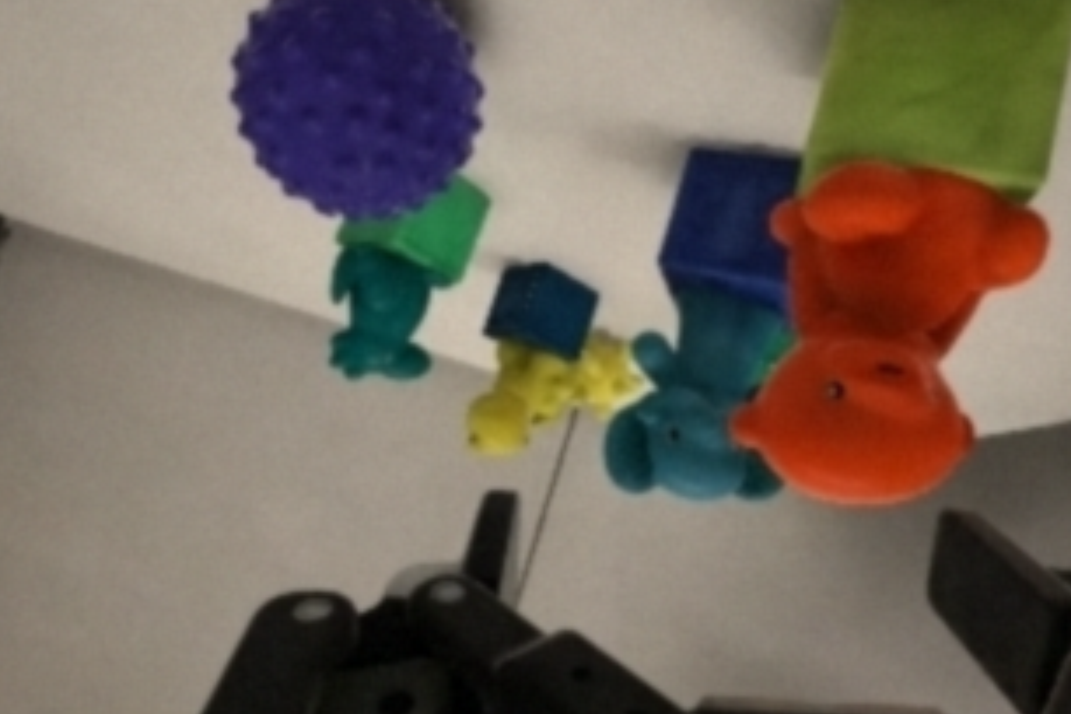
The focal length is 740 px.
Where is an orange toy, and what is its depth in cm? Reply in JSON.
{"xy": [852, 365], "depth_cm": 17.6}
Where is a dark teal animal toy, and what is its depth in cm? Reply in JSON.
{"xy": [376, 278], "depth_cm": 38.2}
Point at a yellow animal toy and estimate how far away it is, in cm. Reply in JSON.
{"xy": [533, 390], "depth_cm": 51.0}
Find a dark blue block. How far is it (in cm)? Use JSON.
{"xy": [526, 313], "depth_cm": 49.9}
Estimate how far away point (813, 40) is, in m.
0.226
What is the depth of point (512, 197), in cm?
41.8
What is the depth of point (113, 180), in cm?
66.9
